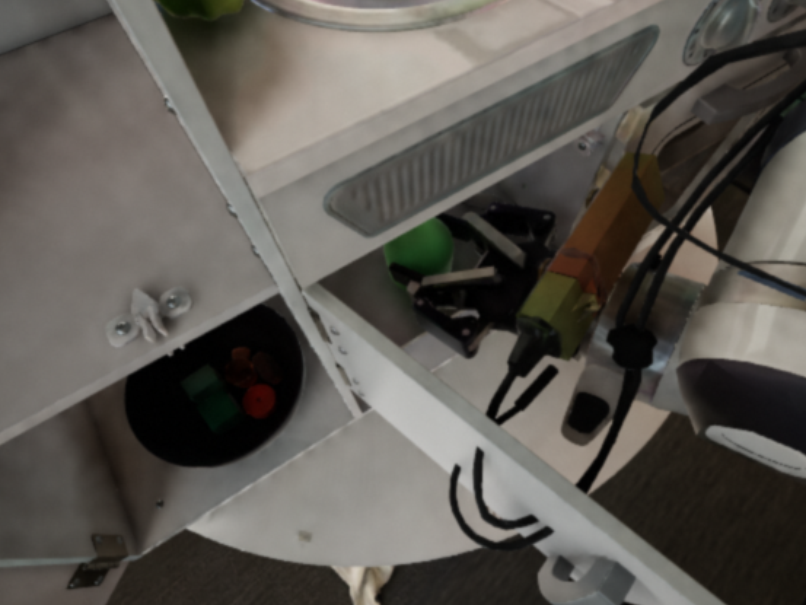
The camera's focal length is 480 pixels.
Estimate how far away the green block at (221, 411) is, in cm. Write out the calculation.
Actual size ≈ 3.8 cm
Endpoints: (210, 396), (231, 426)
Size in pixels = sqrt((231 - 210)^2 + (426 - 396)^2) = 37 px
Distance = focal length * actual size / size in pixels = 480 * 3.8 / 37 = 49.3 cm
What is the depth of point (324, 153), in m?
0.180
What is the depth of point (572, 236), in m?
0.269
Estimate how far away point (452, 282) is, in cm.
36.9
